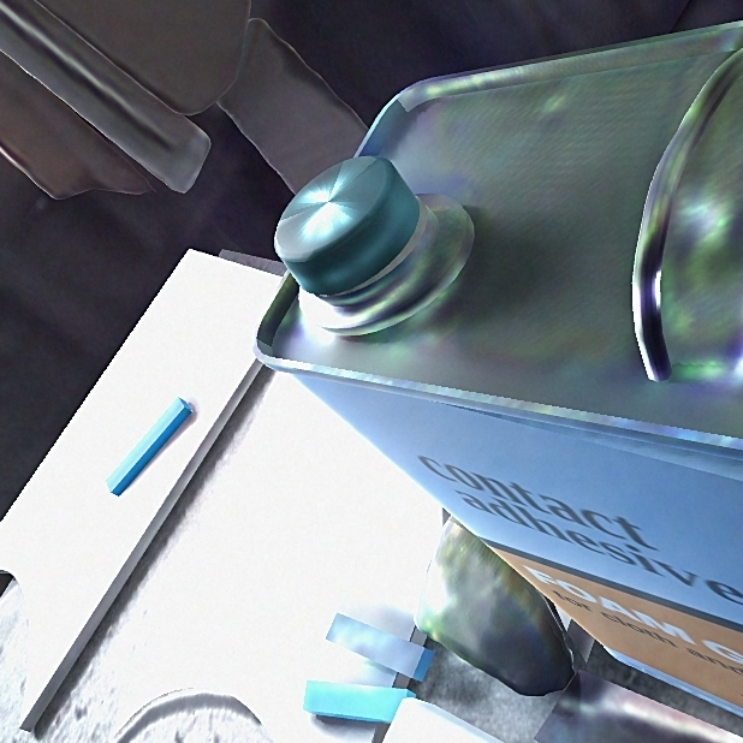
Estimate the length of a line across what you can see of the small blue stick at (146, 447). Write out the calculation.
True size ≈ 10.7 cm
Edge pixels: (109, 491), (186, 402)
Apparent size = sqrt((186 - 109)^2 + (491 - 402)^2) = 118 px
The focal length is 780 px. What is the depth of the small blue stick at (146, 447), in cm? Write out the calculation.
Distance from the camera = focal length * true size / apparent size = 780 * 10.7 / 118 = 70.7 cm
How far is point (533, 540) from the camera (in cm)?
26.3
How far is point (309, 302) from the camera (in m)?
0.223
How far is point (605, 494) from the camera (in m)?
0.181
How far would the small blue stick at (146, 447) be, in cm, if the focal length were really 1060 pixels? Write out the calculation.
Distance from the camera = focal length * true size / apparent size = 1060 * 10.7 / 118 = 96.1 cm
